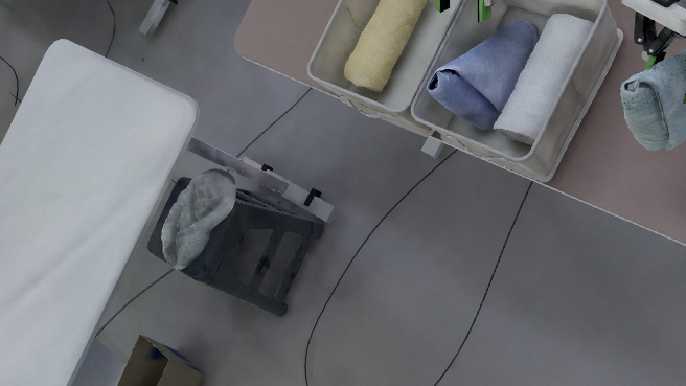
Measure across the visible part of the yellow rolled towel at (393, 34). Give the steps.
Real size ~ 8.0 cm
Endpoints: (368, 22), (407, 41)
Size in the image = sqrt((407 - 368)**2 + (41 - 22)**2) = 43 px
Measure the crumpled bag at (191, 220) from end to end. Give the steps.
Real size ~ 30.9 cm
Endpoints: (165, 258), (227, 171)
Size in the image = sqrt((227 - 165)**2 + (258 - 171)**2) = 107 px
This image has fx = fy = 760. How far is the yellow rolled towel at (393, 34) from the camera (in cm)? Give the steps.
Depth = focal length * real size / size in the image = 760 * 8.0 / 43 = 141.4 cm
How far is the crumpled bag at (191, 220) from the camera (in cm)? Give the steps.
Depth = focal length * real size / size in the image = 760 * 30.9 / 107 = 219.5 cm
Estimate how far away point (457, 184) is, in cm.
227.1
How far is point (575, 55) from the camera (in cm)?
119.5
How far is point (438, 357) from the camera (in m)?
2.169
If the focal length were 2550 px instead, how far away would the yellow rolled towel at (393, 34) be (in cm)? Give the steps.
Depth = focal length * real size / size in the image = 2550 * 8.0 / 43 = 474.4 cm
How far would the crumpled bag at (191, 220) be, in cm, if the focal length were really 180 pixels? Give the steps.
Depth = focal length * real size / size in the image = 180 * 30.9 / 107 = 52.0 cm
